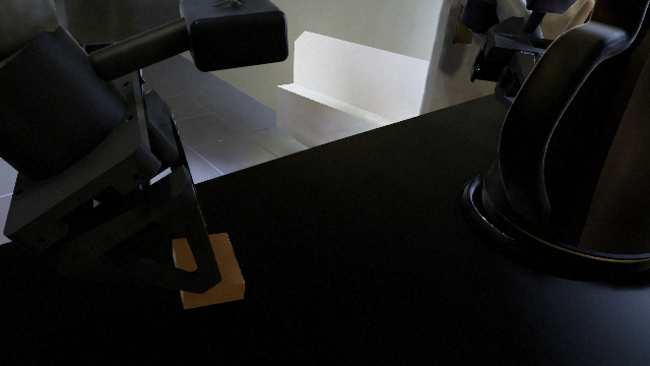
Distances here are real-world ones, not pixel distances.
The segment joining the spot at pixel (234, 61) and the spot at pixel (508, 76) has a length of 43.2 centimetres.
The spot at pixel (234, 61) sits 22.1 centimetres from the camera.
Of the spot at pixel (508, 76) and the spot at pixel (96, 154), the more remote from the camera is the spot at pixel (508, 76).
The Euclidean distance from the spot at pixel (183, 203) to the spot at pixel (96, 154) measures 4.0 centimetres.
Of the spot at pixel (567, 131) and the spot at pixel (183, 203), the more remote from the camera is the spot at pixel (567, 131).
